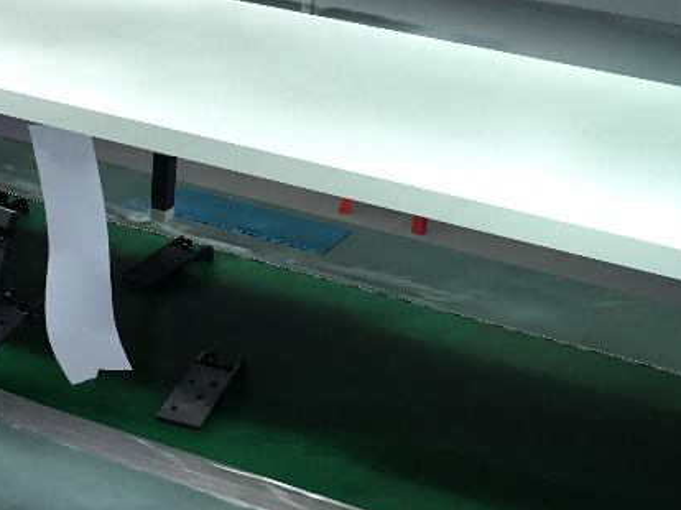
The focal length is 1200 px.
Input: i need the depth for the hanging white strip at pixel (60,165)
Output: 1.72 metres
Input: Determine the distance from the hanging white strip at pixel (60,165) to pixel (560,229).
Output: 0.73 metres
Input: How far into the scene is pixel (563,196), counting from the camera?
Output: 1.53 metres
